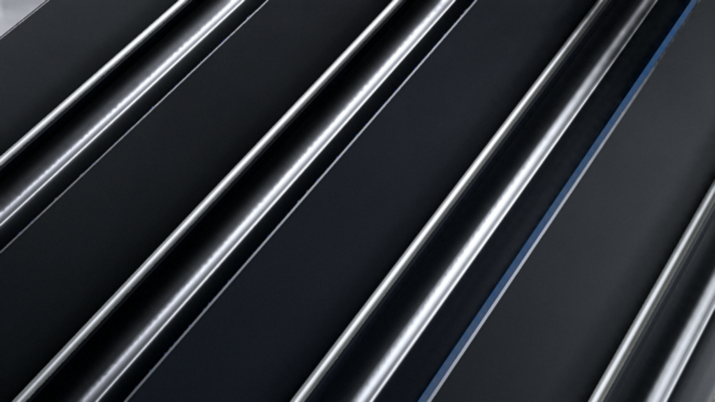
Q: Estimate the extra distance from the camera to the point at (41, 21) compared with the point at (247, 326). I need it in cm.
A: 13.8 centimeters
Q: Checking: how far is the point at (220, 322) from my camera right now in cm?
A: 54.3 centimeters
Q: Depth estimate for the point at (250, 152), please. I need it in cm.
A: 62.4 centimeters
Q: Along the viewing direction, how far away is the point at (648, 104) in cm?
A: 64.0 centimeters
